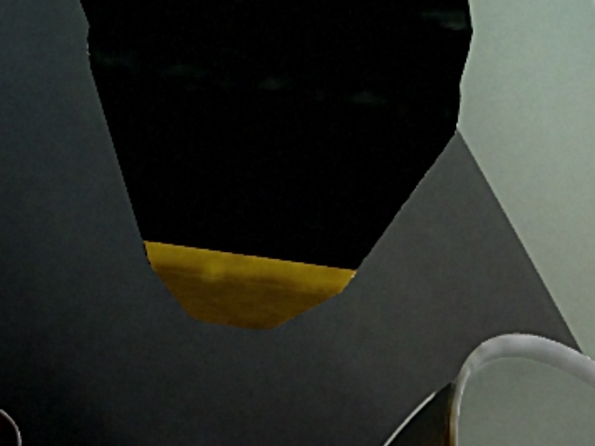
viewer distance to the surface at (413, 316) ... 689 mm
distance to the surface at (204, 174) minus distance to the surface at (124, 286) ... -173 mm
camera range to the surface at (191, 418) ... 529 mm
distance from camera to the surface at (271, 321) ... 403 mm
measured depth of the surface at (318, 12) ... 361 mm
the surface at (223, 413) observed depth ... 544 mm
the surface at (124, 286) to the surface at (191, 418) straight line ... 37 mm
